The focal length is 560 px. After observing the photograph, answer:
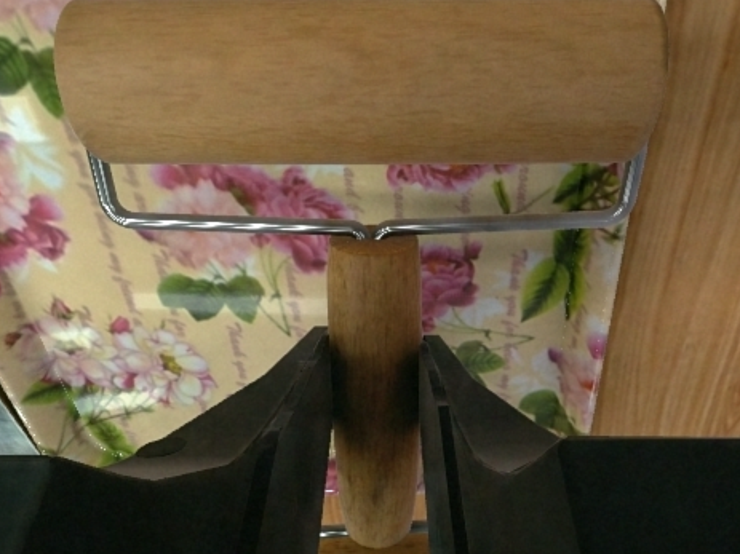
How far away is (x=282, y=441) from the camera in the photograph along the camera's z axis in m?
0.084

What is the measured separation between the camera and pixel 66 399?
22.8 centimetres

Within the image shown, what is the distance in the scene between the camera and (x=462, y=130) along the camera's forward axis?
0.334 ft

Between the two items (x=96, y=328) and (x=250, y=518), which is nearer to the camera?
(x=250, y=518)

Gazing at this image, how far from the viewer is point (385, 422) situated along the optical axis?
134 mm

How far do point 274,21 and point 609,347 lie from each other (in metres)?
0.163

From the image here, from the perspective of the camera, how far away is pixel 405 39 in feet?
0.318

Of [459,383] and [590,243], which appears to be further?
[590,243]

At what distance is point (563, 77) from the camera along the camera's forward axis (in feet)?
0.316

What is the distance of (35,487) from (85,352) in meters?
0.201

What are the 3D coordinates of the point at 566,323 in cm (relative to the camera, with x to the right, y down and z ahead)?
(6.9, 1.6, 19.2)

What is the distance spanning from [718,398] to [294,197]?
178 millimetres

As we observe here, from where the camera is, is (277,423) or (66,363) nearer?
(277,423)

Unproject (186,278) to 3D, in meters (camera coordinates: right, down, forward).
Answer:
(-0.063, 0.001, 0.195)

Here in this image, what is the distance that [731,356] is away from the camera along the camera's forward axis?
0.655ft

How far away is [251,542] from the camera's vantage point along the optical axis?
2.81 inches

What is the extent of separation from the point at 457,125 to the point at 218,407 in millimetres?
64
